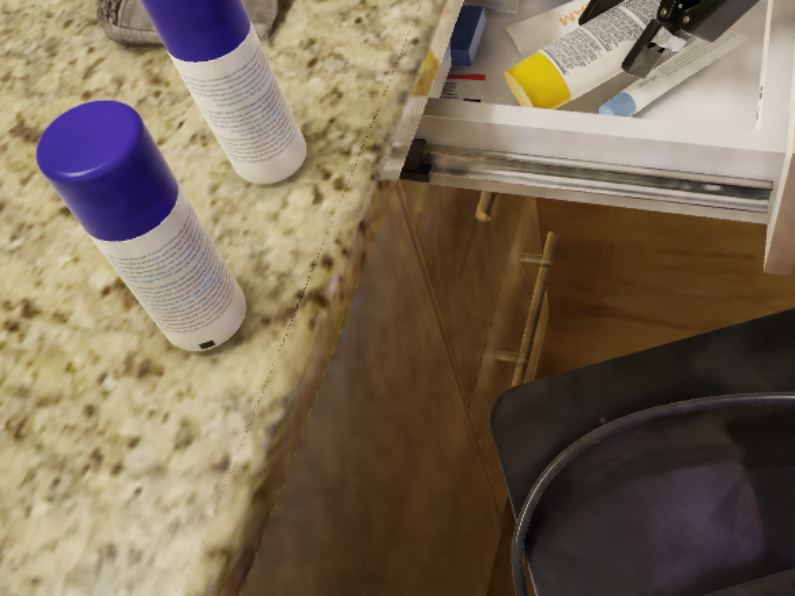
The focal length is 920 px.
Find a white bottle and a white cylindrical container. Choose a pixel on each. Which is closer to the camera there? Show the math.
White bottle: at (202, 319), depth ≈ 37.9 cm
White cylindrical container: at (271, 135), depth ≈ 42.5 cm
Depths: 37.9 < 42.5
Closer to the camera: white bottle
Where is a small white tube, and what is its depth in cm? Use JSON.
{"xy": [688, 55], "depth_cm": 64.1}
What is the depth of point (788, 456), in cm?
47.1
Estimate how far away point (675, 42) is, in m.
0.572
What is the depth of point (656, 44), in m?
0.575
